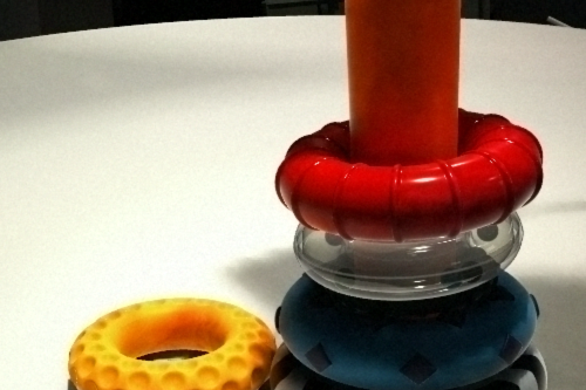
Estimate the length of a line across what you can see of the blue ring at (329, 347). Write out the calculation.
Physical span ≈ 9.3 cm
Edges: (277, 332), (535, 331)
Span in pixels = √((535 − 277)² + (332 − 331)²) = 258 px
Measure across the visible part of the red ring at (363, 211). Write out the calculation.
Physical span ≈ 9.2 cm
Edges: (276, 192), (542, 163)
Span in pixels = √((542 − 276)² + (192 − 163)²) = 268 px
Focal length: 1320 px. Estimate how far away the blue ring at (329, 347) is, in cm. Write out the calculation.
Depth = focal length × physical span ÷ span in pixels = 1320 × 9.3 ÷ 258 = 47.6 cm
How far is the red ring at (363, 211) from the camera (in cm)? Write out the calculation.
Depth = focal length × physical span ÷ span in pixels = 1320 × 9.2 ÷ 268 = 45.3 cm
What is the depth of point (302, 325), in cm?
48.9
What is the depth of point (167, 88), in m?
1.03
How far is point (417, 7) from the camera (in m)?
0.44
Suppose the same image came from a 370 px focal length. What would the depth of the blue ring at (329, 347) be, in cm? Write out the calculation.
Depth = focal length × physical span ÷ span in pixels = 370 × 9.3 ÷ 258 = 13.3 cm
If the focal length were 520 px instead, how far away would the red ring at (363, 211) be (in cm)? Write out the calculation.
Depth = focal length × physical span ÷ span in pixels = 520 × 9.2 ÷ 268 = 17.9 cm
